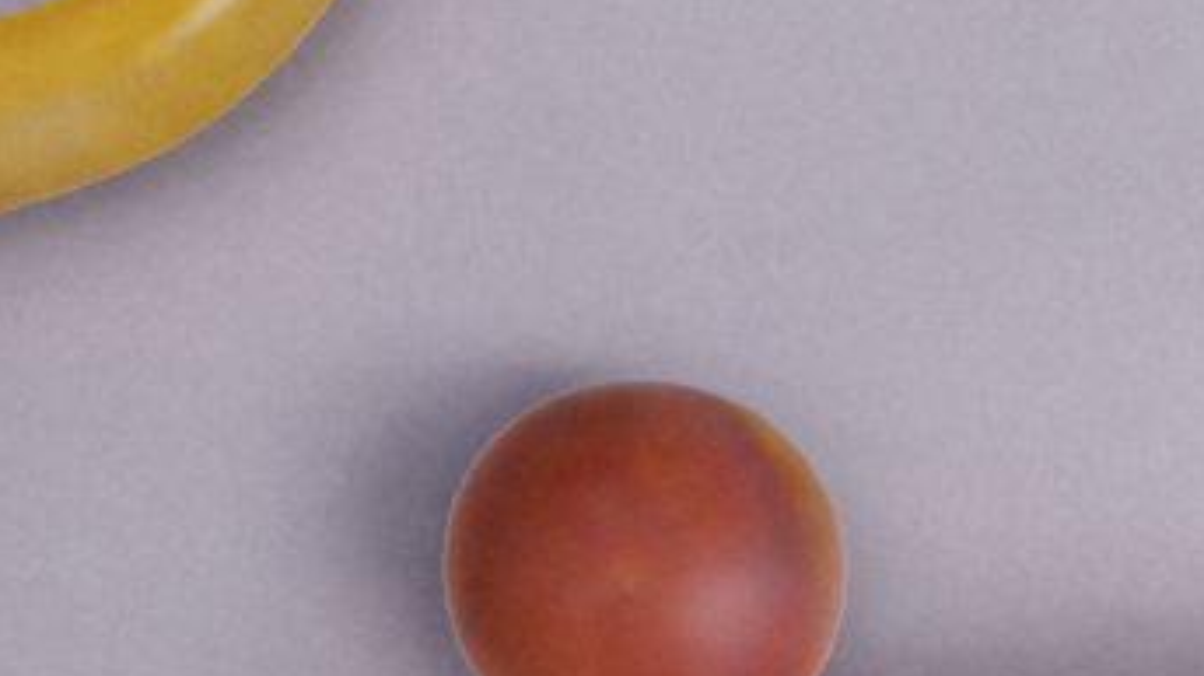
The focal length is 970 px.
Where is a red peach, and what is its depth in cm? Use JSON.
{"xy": [565, 572], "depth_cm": 13.8}
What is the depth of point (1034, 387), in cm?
20.3
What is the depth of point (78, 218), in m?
0.21
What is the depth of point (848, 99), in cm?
21.9
